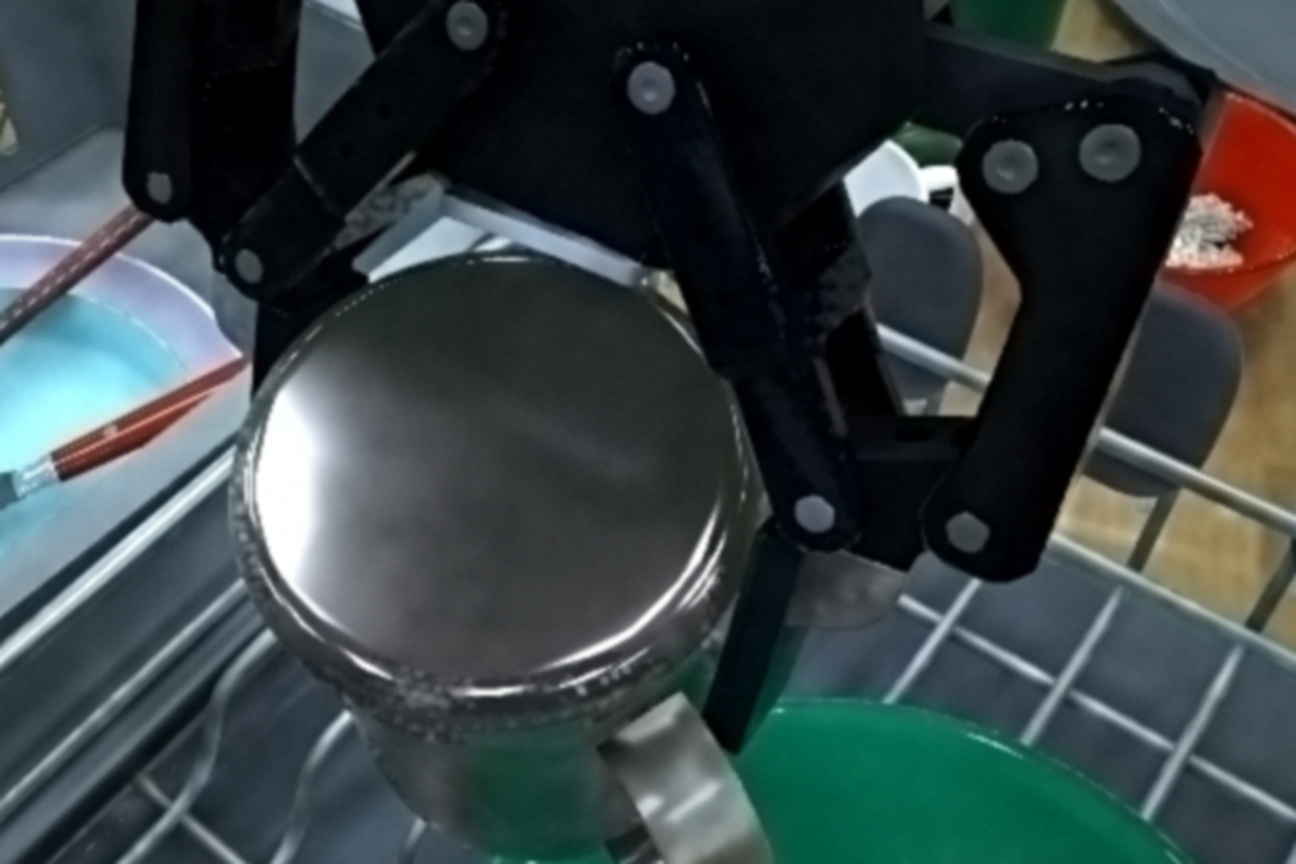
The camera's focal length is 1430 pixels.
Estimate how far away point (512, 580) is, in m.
0.192
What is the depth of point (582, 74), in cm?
17.9
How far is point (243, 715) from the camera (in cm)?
39.1
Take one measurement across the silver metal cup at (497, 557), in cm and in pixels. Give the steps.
Real size ≈ 10.4 cm
Endpoints: (485, 250), (510, 858)
Apparent size = √((510 - 485)² + (858 - 250)²) = 609 px
